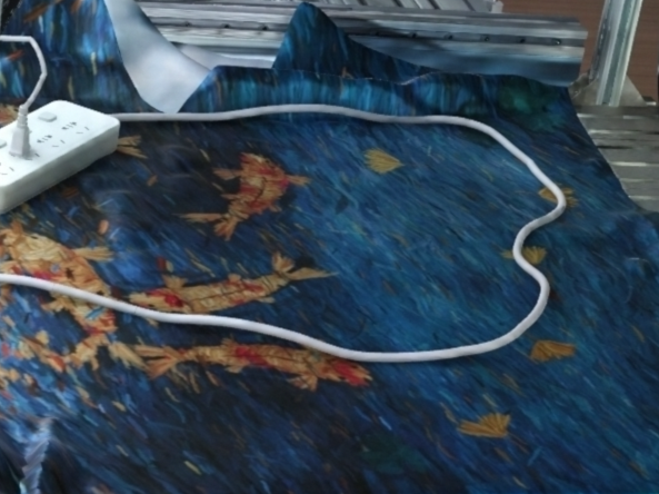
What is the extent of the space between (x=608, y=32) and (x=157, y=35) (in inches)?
18.61

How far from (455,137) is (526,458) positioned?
635 mm

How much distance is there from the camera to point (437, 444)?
6.688 ft

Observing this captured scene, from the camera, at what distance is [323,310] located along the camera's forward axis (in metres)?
2.22

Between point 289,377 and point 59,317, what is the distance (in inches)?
7.75

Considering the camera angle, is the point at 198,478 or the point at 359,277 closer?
the point at 198,478

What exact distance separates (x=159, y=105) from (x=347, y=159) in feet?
0.63

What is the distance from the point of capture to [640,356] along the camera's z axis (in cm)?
222.8

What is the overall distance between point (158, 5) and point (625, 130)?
0.50 metres

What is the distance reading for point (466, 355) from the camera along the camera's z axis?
2.18 m

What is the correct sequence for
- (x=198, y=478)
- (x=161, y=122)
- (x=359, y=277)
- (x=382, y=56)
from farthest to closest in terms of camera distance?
(x=382, y=56) > (x=161, y=122) > (x=359, y=277) > (x=198, y=478)

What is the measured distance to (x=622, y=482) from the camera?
2.03 m

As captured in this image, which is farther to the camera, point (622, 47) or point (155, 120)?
point (622, 47)

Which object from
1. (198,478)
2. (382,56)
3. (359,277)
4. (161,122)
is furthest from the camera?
(382,56)

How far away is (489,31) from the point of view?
2.73 meters

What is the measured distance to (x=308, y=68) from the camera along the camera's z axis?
265.9cm

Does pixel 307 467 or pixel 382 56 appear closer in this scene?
pixel 307 467

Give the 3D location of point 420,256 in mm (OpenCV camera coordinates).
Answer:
(81, 8, 2346)

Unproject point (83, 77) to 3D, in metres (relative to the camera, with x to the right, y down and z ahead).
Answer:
(-0.238, -0.165, 2.558)

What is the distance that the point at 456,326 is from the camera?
7.313ft

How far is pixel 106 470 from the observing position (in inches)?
75.83

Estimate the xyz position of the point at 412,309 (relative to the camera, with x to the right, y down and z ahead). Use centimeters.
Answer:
(7.1, 5.4, 224.6)

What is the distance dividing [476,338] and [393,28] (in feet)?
1.88
